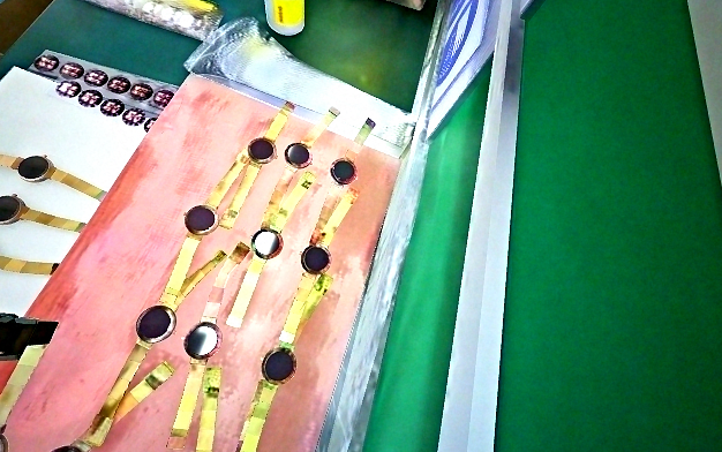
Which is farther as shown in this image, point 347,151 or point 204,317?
point 347,151

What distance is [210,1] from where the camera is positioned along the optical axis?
0.565 metres

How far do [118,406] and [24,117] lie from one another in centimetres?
43.3

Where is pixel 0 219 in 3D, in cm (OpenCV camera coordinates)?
(-45.4, -0.8, 38.5)

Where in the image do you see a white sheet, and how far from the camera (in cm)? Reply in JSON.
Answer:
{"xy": [9, 106], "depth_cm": 43.9}

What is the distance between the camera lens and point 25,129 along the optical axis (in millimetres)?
434

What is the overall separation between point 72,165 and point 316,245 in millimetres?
368

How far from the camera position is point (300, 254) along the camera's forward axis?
395 millimetres

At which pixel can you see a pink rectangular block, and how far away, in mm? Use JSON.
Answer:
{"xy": [112, 251], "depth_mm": 355}

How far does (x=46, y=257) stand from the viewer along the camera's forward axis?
392 millimetres

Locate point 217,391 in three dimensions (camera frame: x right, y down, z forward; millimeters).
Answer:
(-153, 176, 331)

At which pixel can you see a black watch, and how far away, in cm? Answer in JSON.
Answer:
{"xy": [32, 171], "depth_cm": 41.0}

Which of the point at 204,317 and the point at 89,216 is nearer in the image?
the point at 204,317

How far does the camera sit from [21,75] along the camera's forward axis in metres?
0.457

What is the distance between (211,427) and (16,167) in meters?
0.427

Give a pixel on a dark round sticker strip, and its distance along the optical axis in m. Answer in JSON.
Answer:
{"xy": [105, 103], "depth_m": 0.470}

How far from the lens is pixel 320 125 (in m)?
0.466

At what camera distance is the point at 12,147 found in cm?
42.3

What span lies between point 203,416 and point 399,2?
2.642 ft

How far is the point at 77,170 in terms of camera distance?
1.422 feet

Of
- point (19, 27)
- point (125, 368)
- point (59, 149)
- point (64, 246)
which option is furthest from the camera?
point (19, 27)
